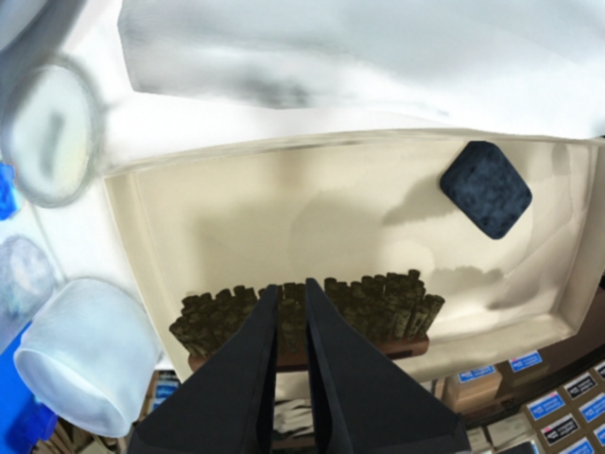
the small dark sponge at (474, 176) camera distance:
135 millimetres.
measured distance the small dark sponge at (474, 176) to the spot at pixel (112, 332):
221 millimetres.
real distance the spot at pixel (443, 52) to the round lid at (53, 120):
212 millimetres.
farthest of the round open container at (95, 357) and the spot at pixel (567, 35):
The round open container at (95, 357).
